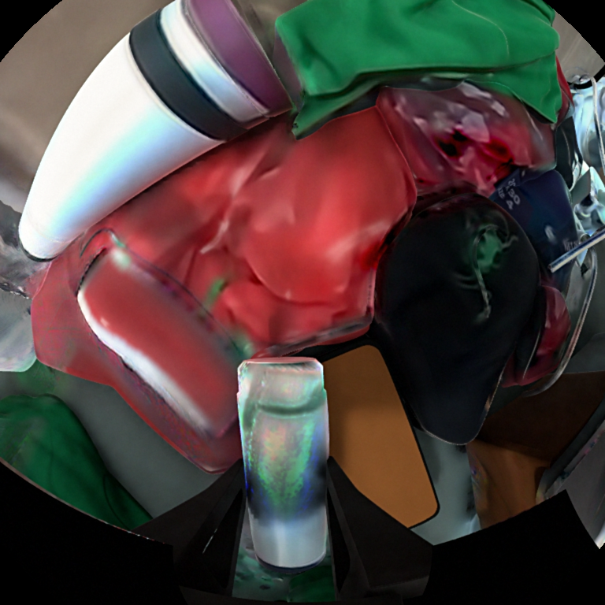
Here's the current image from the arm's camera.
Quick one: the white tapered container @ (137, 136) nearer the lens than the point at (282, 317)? Yes
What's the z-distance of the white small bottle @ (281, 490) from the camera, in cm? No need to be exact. About 9 centimetres
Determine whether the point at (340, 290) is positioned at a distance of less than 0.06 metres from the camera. No
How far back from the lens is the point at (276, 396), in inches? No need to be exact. About 4 inches
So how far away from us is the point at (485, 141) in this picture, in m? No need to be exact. About 0.09 metres
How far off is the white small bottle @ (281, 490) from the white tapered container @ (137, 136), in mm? About 147 millimetres
